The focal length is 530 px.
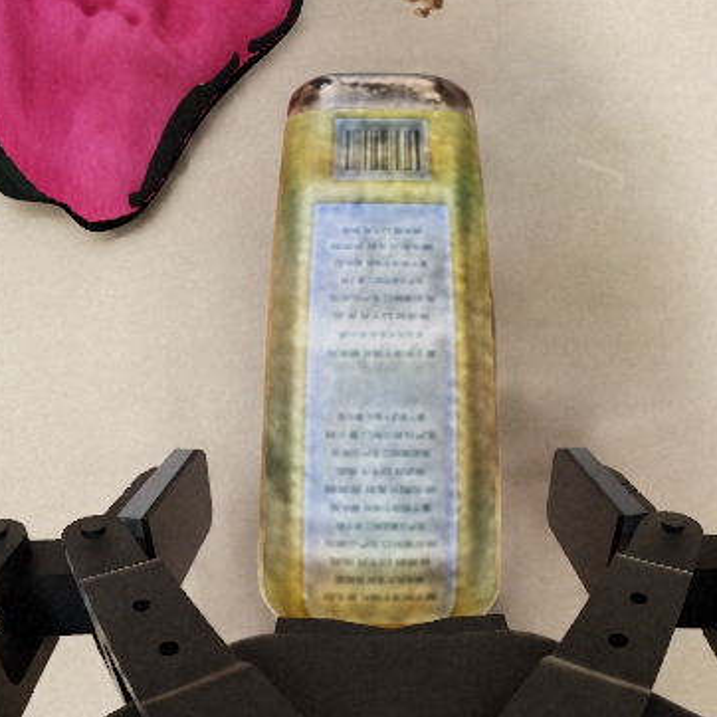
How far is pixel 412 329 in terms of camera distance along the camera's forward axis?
124 millimetres

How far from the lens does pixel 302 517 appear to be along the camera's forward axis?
115mm

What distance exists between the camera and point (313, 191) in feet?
0.44

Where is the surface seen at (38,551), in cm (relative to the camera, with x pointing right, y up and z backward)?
(-5.8, -3.6, -8.0)

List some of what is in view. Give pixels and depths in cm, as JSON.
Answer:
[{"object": "plastic bottle", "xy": [405, 357], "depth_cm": 12.3}]

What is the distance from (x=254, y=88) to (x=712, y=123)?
22.8 centimetres

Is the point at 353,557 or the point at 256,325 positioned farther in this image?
the point at 256,325

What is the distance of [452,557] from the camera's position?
11.2 centimetres

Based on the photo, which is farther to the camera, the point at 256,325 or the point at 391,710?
the point at 256,325

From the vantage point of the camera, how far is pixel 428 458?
117mm

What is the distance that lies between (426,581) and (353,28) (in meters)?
0.24

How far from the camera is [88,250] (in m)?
0.20

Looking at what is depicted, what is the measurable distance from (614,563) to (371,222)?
0.320 feet

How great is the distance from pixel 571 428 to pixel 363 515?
0.322 ft

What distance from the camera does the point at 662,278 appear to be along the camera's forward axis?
0.622ft

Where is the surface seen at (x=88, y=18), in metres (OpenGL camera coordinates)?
(-0.108, 0.133, -0.159)

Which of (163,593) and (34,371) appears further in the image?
(34,371)

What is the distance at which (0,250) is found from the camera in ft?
0.66
